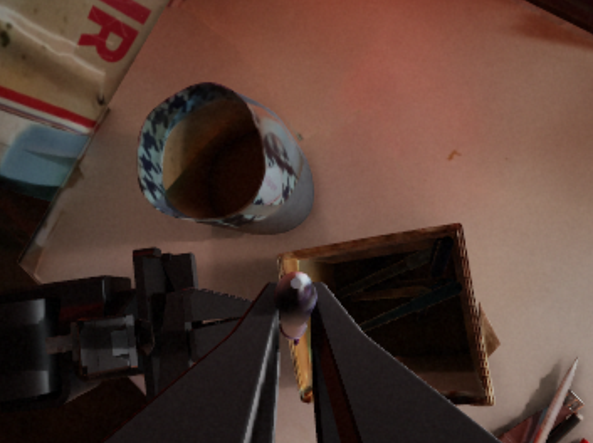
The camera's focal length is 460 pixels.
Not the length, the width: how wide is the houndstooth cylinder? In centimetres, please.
11.1 cm

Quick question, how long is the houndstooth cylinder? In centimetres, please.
16.9 cm

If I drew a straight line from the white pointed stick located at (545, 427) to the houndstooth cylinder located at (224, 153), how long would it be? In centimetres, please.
40.8 cm

